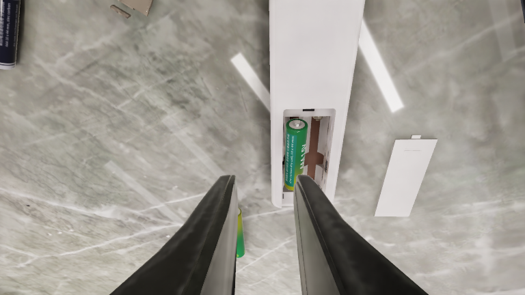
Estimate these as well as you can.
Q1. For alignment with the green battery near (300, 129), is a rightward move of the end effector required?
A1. Yes

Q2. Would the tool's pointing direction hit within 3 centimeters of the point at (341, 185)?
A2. No

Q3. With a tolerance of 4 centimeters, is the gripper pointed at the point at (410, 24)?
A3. No

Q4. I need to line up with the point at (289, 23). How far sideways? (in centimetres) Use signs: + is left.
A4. -0.8

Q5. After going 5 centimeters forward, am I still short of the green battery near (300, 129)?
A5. No

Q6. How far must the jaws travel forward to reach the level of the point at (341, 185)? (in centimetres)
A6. 7.1

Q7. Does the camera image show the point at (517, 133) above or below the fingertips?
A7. Above

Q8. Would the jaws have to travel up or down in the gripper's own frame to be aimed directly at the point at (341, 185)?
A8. down

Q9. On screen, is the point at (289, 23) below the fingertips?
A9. No

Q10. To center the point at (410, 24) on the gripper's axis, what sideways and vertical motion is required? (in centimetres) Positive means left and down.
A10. -6.6, -6.7

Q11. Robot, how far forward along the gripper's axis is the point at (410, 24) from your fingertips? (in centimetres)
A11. 5.4

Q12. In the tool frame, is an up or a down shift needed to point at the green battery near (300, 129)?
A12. up

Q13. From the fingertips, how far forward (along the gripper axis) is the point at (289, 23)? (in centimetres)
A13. 3.2

